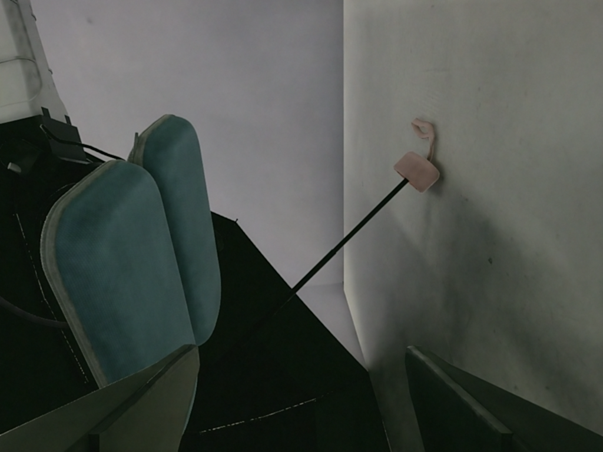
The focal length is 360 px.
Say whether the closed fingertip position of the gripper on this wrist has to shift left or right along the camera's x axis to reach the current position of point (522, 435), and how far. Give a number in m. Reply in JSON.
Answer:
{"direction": "right", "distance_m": 0.050}

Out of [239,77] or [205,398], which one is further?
[239,77]

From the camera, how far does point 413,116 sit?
38.6 centimetres

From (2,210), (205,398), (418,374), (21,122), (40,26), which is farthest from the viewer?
(40,26)

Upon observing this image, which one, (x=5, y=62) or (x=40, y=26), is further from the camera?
(x=40, y=26)

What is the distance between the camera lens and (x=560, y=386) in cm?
20.5

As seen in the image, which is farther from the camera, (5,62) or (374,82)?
(374,82)

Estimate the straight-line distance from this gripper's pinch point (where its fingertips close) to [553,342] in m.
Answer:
0.152

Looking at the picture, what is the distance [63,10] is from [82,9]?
1.35 inches

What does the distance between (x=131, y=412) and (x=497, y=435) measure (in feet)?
0.303

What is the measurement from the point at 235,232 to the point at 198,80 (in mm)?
331

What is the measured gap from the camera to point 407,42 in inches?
15.10

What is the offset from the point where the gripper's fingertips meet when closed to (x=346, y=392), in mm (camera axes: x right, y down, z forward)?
(89, 269, 574)

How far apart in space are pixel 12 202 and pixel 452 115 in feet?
1.824

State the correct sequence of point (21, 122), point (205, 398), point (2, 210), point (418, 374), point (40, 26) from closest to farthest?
point (418, 374) < point (21, 122) < point (2, 210) < point (205, 398) < point (40, 26)

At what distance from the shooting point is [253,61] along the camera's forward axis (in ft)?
2.466

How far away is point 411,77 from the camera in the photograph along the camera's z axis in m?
0.381

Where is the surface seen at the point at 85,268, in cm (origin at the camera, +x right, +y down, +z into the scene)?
(-8.1, 1.6, 13.6)

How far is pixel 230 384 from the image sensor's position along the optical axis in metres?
0.645

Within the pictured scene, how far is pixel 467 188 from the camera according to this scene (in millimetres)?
286

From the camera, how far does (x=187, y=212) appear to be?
232mm

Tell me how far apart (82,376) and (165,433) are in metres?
0.451

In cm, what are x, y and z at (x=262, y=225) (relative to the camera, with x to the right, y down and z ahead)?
(-9.9, -0.1, 93.1)

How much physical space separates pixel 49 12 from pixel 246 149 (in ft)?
1.458

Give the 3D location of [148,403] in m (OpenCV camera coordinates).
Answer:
(-0.045, 0.052, 0.106)

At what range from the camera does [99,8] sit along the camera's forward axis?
0.693 metres

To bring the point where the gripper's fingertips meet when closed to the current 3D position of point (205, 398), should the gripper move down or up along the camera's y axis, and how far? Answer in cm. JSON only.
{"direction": "down", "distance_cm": 21.9}
